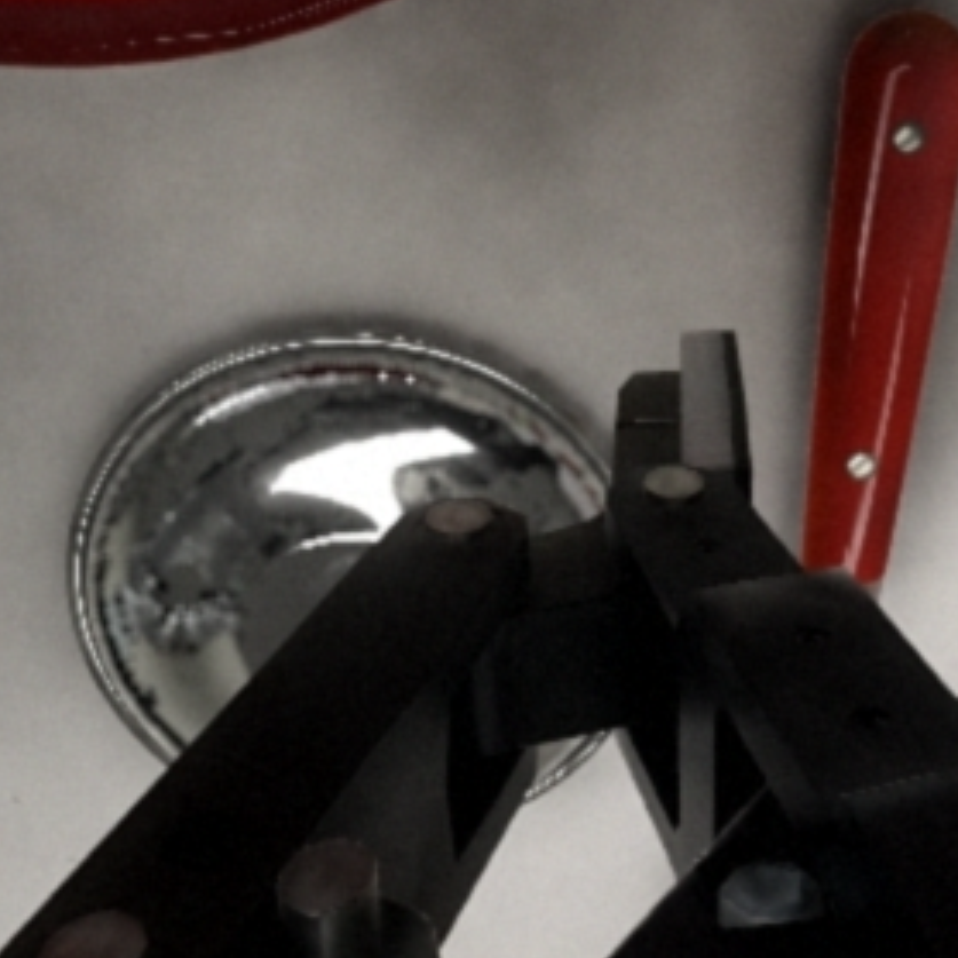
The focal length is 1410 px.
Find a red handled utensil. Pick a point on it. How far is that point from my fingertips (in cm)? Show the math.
Where the fingertips would meet: pixel (914, 399), depth ≈ 17.1 cm
Red handled utensil: pixel (884, 279), depth ≈ 20.1 cm
Ahead = object depth - fingertip depth = 20.1 - 17.1 = 3.0 cm
Right of the fingertips ≈ 0.1 cm
Down from the fingertips ≈ -1.5 cm
Straight-line distance = sqrt(ahead^2 + right^2 + down^2) = sqrt(3.0^2 + 0.1^2 + (-1.5)^2) = 3.4 cm
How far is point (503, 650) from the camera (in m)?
0.115
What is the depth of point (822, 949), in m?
0.078
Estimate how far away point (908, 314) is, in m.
0.203
